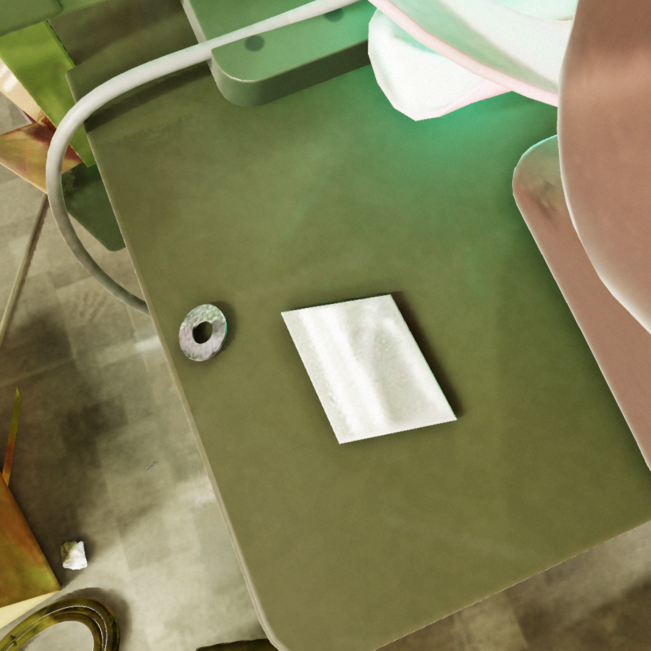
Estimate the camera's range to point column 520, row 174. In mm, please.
150

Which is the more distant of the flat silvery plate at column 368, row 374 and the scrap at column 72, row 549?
scrap

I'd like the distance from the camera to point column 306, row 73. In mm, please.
174

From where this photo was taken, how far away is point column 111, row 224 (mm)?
251

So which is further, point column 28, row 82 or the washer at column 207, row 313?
point column 28, row 82

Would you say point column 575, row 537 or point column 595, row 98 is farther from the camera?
point column 575, row 537

